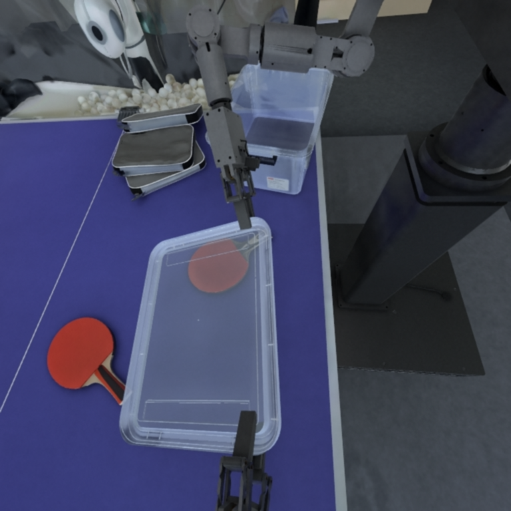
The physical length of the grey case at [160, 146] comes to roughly 27.2 cm.
